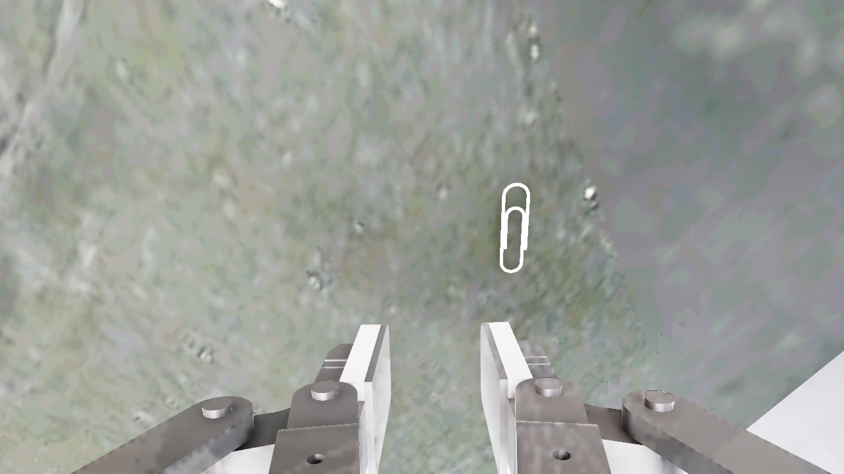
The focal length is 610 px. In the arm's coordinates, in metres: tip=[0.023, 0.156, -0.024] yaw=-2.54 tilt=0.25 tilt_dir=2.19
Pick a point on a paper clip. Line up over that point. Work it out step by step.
Paper clip: at (502, 244)
Going straight down, the gripper lands at: (433, 294)
Error right in the picture ≈ 0.020 m
Error up in the picture ≈ 0.018 m
Picture right, in the arm's axes = (cos(yaw), sin(yaw)) = (cos(-2.54), sin(-2.54)) = (-0.824, -0.566)
Picture up, in the arm's axes = (-sin(yaw), cos(yaw)) = (0.566, -0.824)
Move = error right × picture right + error up × picture up = 0.020 × (-0.824, -0.566) + 0.018 × (0.566, -0.824) = (-0.006, -0.026) m
New position = tip + move = (0.023, 0.156) + (-0.006, -0.026) = (0.017, 0.130) m
Length of the move = √((-0.006)² + (-0.026)²) = 0.027 m
Already lined up (within 0.02 m)? 0.027 ≥ 0.02, so no
